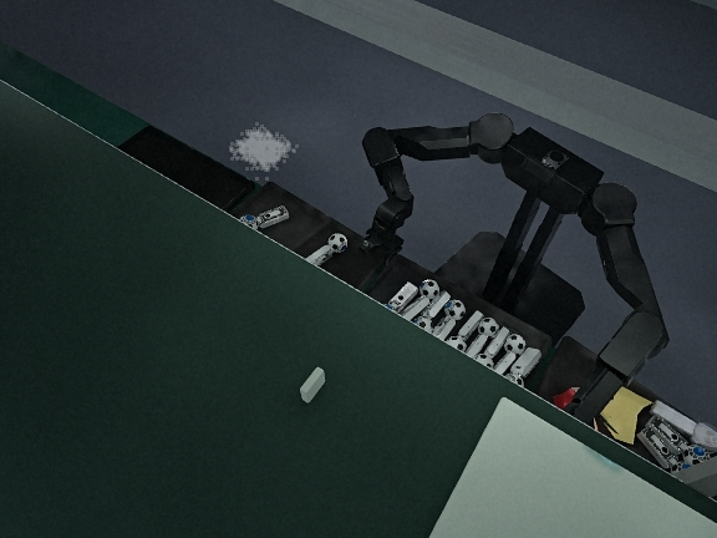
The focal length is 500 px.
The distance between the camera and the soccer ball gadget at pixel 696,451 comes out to 127 cm.
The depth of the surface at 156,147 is 197 cm.
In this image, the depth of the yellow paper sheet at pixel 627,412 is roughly 138 cm.
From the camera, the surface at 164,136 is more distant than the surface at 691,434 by 66 cm.
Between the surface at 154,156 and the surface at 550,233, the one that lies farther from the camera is the surface at 154,156.
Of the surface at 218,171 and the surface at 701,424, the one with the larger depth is the surface at 218,171.
